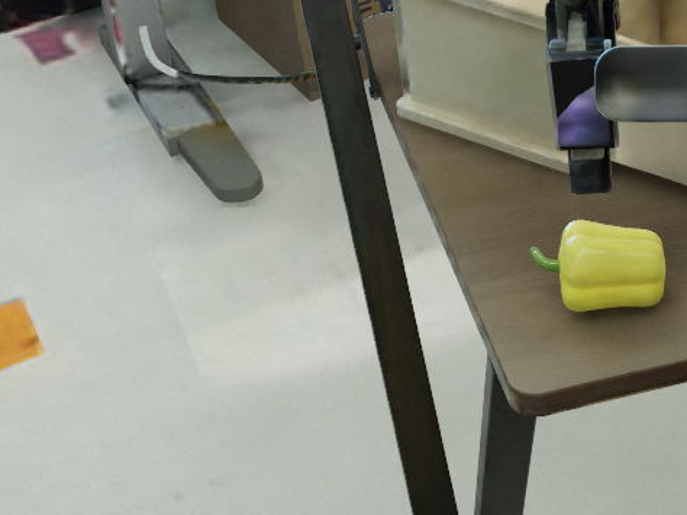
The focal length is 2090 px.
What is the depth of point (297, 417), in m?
2.241
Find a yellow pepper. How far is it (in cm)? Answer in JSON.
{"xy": [608, 256], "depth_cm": 114.5}
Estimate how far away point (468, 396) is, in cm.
224.2
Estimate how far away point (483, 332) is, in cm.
116.9
